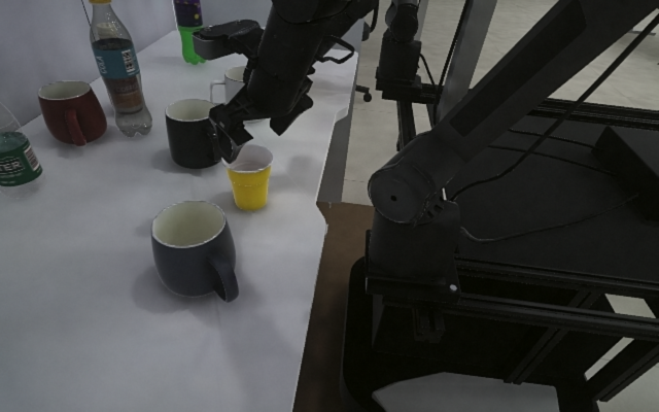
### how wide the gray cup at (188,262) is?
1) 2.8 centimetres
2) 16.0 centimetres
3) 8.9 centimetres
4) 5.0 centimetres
3

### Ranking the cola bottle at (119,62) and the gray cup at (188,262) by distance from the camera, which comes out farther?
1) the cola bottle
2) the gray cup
1

